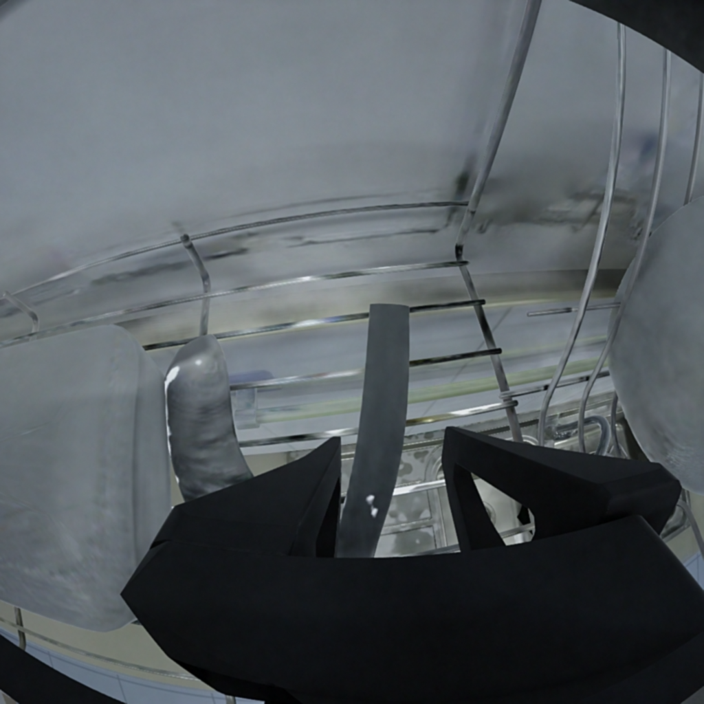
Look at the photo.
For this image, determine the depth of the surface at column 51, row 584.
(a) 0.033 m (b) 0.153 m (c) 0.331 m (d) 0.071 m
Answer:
(d) 0.071 m
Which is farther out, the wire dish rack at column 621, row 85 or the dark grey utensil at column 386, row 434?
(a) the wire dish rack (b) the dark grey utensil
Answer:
(b) the dark grey utensil
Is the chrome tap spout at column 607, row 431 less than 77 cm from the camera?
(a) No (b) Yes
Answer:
(b) Yes
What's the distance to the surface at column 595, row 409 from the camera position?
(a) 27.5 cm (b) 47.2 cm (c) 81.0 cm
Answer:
(c) 81.0 cm
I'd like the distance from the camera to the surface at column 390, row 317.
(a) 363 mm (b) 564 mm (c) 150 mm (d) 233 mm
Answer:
(c) 150 mm
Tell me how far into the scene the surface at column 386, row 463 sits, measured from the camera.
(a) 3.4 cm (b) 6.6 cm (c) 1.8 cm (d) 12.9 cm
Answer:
(d) 12.9 cm
